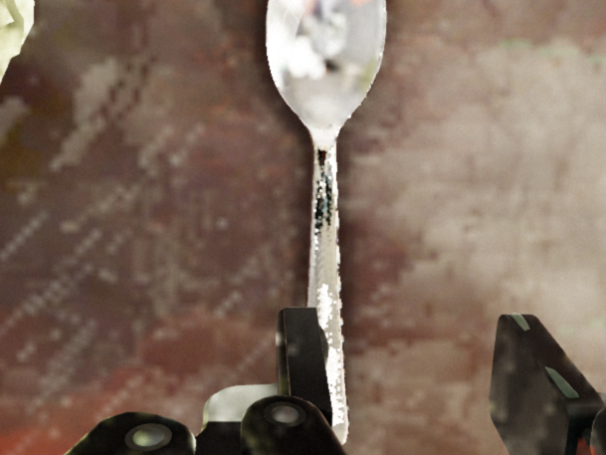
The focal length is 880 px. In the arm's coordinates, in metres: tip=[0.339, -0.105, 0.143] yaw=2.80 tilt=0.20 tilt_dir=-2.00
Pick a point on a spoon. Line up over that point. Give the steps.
Spoon: pixel (321, 36)
Where the gripper would land: (352, 288)
Gap right in the picture ≈ -0.012 m
Gap up in the picture ≈ 0.066 m
Picture right, in the arm's axes = (cos(yaw), sin(yaw)) = (cos(2.80), sin(2.80)) = (-0.942, 0.335)
Picture up, in the arm's axes = (-sin(yaw), cos(yaw)) = (-0.335, -0.942)
Move = gap right × picture right + gap up × picture up = -0.012 × (-0.942, 0.335) + 0.066 × (-0.335, -0.942) = (-0.011, -0.066) m
Goal = tip + move = (0.339, -0.105) + (-0.011, -0.066) = (0.328, -0.171) m
Distance to move = √((-0.011)² + (-0.066)²) = 0.067 m
Lined up already (within 0.02 m)? 0.067 ≥ 0.02, so no
